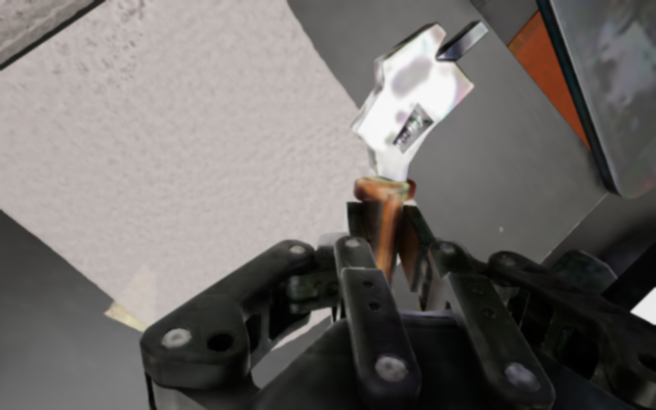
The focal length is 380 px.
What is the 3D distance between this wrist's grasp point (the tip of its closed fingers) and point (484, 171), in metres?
0.161

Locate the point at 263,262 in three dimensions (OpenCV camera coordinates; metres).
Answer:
(-0.019, 0.017, 0.114)

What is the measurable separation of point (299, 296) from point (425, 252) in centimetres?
4.8

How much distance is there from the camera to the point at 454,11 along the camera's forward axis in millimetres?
250

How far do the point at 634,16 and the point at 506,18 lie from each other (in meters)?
0.872

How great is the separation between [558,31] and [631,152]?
12.2 centimetres

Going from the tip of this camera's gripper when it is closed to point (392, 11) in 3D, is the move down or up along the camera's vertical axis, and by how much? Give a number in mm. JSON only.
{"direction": "up", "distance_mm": 131}

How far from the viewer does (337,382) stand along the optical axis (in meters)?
0.078

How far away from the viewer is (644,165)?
1.011ft

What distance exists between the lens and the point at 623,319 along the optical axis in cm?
10.0

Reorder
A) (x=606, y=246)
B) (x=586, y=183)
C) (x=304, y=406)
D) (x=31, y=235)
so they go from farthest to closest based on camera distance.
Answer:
(x=606, y=246)
(x=586, y=183)
(x=31, y=235)
(x=304, y=406)

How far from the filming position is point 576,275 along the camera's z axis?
4.015ft

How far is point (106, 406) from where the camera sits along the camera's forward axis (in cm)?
29.8

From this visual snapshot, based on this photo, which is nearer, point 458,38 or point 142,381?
point 458,38

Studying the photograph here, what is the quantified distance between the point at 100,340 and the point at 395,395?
11.05 inches

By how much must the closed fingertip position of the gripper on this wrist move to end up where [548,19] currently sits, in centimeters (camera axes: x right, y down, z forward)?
(12.5, -13.3, 8.2)

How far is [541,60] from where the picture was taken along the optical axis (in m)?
1.061

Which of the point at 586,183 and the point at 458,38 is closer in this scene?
the point at 458,38

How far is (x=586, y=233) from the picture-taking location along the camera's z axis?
133.6cm

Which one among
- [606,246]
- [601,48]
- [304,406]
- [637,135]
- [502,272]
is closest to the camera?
[304,406]

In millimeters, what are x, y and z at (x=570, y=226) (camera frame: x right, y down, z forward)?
(213, 18, 335)

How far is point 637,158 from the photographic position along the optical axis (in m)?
0.304

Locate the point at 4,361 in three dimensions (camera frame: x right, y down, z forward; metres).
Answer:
(-0.226, 0.109, 0.267)

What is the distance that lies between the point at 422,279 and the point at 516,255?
0.105 ft

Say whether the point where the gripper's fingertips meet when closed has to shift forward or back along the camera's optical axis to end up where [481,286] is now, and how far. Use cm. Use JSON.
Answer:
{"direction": "back", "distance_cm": 7.3}

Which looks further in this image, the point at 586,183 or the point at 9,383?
the point at 586,183

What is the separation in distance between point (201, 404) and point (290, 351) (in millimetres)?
252
